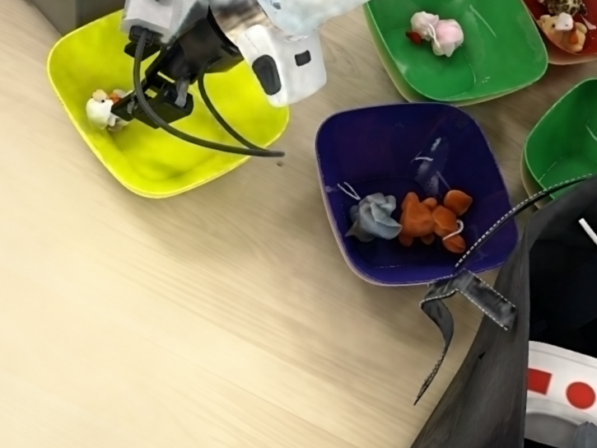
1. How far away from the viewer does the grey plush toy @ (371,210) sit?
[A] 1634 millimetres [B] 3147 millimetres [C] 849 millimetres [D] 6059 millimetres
C
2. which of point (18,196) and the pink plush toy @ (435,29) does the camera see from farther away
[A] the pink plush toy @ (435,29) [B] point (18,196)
A
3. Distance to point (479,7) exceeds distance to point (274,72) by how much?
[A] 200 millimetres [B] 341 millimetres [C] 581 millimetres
B
